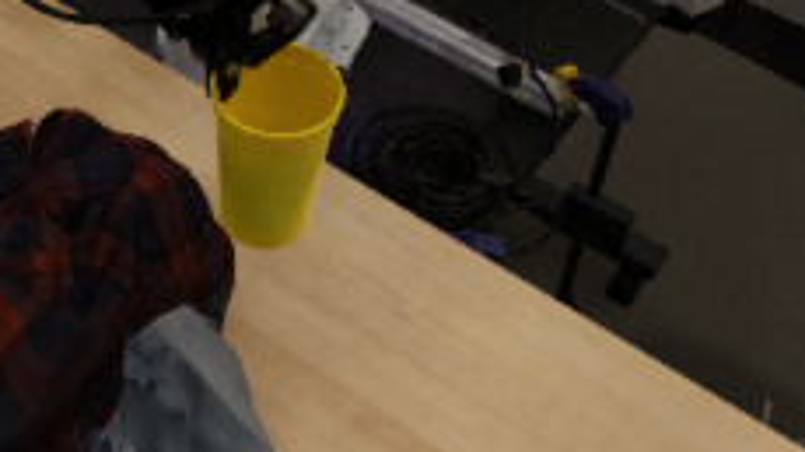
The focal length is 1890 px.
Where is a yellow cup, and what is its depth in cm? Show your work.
Position in the image: (285, 183)
Endpoints: (217, 151), (328, 141)
Size in pixels = √((328 - 217)² + (151 - 141)²) = 111 px
Physical size ≈ 7.3 cm
Distance = focal length · physical size / size in pixels = 1890 · 7.3 / 111 = 124.3 cm
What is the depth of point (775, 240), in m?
2.88
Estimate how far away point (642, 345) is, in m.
2.72
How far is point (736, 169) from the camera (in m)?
2.98
